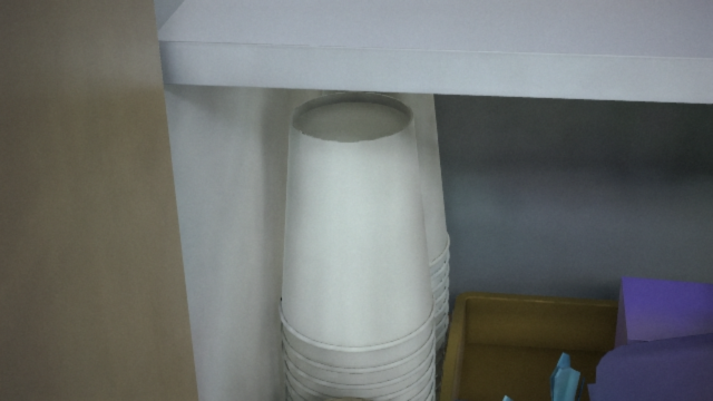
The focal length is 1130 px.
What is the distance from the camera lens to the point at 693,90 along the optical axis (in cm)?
34.8

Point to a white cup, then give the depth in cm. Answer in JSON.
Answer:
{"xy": [355, 167], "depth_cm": 50.1}

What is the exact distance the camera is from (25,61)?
0.25 meters

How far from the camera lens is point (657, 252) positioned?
0.70 meters

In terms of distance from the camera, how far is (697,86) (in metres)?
0.35

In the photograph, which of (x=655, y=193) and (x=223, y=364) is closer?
(x=223, y=364)

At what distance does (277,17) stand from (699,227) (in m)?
0.39

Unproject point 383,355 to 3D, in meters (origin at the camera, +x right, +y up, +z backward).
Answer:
(0.013, -0.075, -0.542)

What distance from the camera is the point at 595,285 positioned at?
721mm

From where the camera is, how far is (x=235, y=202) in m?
0.49

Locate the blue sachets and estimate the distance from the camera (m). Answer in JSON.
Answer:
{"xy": [562, 387], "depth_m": 0.564}

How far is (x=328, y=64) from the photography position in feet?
1.19

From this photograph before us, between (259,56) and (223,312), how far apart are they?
149 millimetres

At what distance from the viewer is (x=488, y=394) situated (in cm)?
67.6

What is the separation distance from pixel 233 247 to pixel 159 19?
13.8 cm

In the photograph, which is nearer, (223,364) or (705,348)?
(223,364)

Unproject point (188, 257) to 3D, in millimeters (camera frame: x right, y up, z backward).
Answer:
(-63, -22, -425)

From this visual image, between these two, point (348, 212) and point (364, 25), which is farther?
point (348, 212)
